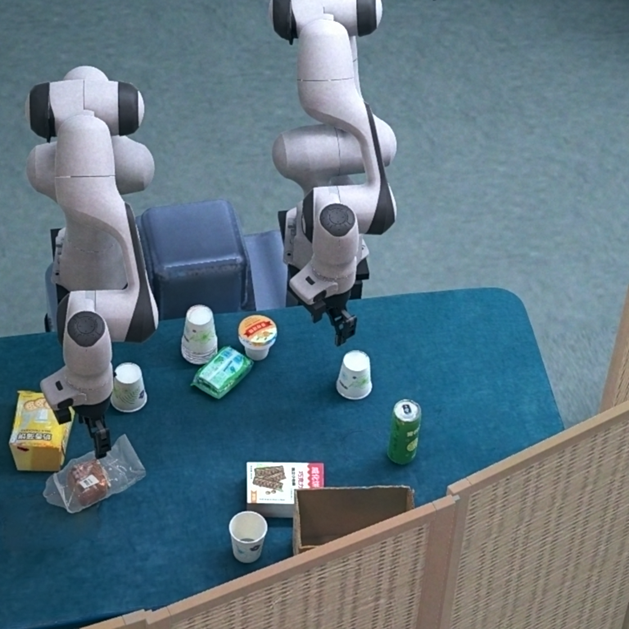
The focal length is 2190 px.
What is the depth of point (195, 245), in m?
4.731
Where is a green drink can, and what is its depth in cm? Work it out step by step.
Position in the image: (407, 451)
Opposite edges: (390, 429), (418, 433)
Apparent span = sqrt((418 - 390)**2 + (433 - 429)**2) = 28 px
Physical span ~ 5.6 cm
Distance from the camera = focal length * physical span / apparent span = 2190 * 5.6 / 28 = 438.0 cm
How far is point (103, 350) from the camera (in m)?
3.958
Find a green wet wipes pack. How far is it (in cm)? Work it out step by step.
Position in the image: (217, 371)
Opposite edges: (203, 391), (241, 353)
Apparent span = sqrt((241 - 203)**2 + (391 - 353)**2) = 54 px
Physical span ~ 11.7 cm
Distance from the camera = focal length * physical span / apparent span = 2190 * 11.7 / 54 = 474.5 cm
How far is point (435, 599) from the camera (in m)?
3.367
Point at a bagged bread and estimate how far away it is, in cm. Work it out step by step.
Position in the image: (84, 483)
Opposite edges: (46, 499), (136, 456)
Apparent span = sqrt((136 - 46)**2 + (499 - 456)**2) = 100 px
Physical span ~ 19.6 cm
Distance from the camera = focal length * physical span / apparent span = 2190 * 19.6 / 100 = 429.2 cm
